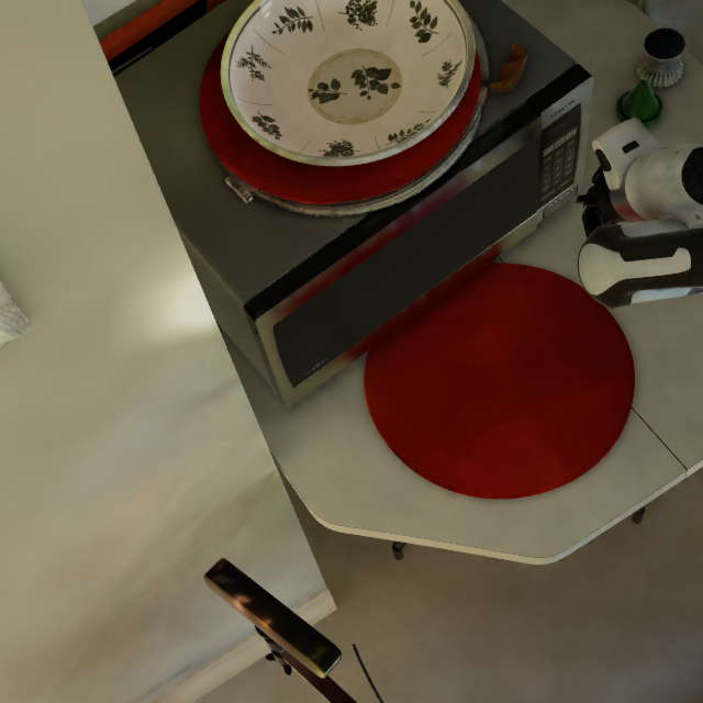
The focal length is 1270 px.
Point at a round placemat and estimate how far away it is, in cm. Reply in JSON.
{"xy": [431, 176], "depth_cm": 162.0}
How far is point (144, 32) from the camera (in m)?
1.843
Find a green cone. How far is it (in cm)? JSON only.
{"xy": [635, 105], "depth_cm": 192.1}
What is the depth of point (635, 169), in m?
1.550
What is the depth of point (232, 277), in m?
1.622
